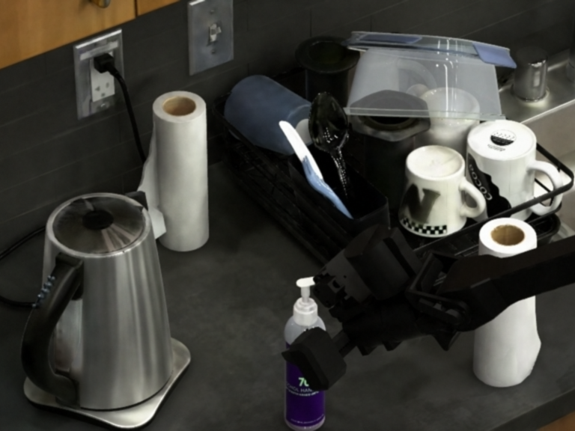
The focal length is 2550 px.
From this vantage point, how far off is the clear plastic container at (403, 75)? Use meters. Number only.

3.13

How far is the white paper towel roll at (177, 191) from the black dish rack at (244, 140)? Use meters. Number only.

0.11

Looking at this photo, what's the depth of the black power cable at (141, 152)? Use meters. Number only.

3.20

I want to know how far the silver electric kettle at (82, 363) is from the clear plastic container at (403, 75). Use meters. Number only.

0.55

